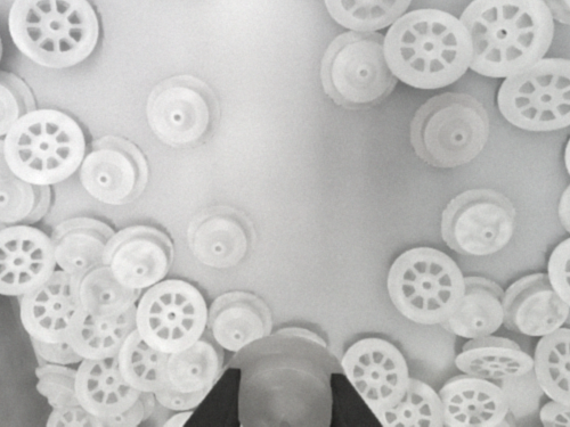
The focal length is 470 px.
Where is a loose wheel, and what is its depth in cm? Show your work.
Location: (463, 221)
Edge pixels: (440, 222), (516, 222)
Apparent size = 516 - 440 = 76 px
Real size: about 2.8 cm
Depth = focal length * real size / apparent size = 470 * 2.8 / 76 = 17.3 cm
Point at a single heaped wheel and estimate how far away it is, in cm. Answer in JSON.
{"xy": [474, 361], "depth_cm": 19.0}
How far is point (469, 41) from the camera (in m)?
0.154
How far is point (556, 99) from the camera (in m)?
0.156
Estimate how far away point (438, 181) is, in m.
0.180
